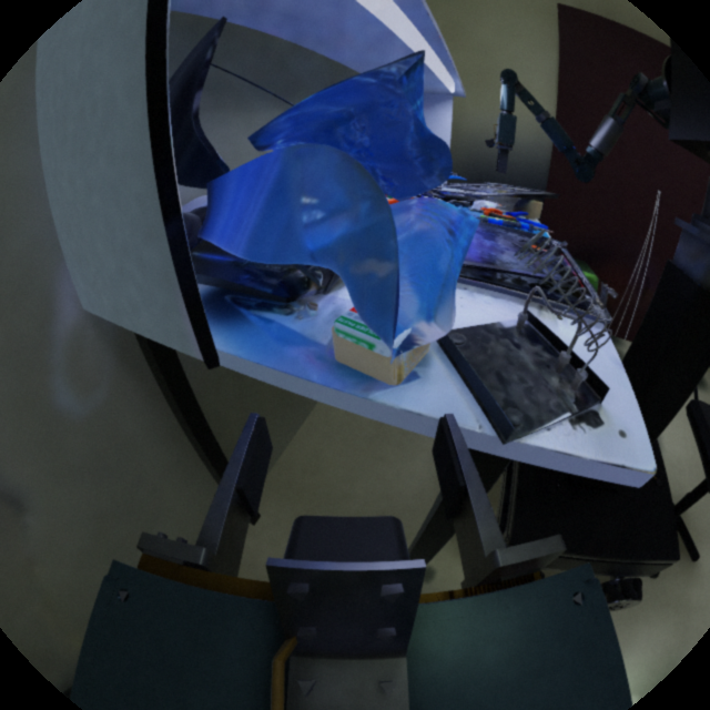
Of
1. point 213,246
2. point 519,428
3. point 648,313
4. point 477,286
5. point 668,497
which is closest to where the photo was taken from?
point 519,428

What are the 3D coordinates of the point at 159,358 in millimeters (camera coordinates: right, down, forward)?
(-290, 6, 394)

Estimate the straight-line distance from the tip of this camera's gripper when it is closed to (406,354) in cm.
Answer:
7.1

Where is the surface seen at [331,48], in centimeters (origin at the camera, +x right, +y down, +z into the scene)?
(-5.9, -76.0, 49.2)

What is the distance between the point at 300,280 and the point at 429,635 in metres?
0.30

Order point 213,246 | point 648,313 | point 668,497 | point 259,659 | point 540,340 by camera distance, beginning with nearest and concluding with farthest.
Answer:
point 259,659 → point 540,340 → point 213,246 → point 648,313 → point 668,497

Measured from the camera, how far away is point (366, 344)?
0.19 metres

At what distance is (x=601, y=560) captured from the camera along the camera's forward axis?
1.437 ft

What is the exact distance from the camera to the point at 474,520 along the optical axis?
0.09m

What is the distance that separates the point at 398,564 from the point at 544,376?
0.687 ft

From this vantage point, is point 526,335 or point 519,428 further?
point 526,335

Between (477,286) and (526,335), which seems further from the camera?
(477,286)

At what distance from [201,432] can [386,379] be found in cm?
45.9

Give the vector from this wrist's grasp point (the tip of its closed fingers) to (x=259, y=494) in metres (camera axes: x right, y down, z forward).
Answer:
(-0.040, 0.023, -0.022)

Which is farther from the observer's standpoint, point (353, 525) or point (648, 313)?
point (648, 313)

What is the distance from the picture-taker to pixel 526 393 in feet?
0.63

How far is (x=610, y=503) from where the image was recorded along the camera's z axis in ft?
1.71

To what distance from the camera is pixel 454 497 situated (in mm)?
108

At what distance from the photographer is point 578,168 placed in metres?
0.59

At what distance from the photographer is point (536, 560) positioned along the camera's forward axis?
0.231 feet

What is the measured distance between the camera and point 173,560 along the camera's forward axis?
0.224 feet

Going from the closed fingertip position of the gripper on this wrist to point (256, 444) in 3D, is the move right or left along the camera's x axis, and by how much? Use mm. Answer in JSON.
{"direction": "left", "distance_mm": 40}

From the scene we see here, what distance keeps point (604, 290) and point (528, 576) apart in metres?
0.36

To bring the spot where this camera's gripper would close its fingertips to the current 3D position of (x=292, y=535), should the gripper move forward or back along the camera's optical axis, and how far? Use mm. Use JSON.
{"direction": "back", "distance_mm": 89}

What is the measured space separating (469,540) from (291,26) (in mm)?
773

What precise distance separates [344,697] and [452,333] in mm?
242

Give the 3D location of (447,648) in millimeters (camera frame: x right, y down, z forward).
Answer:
(22, 71, 48)
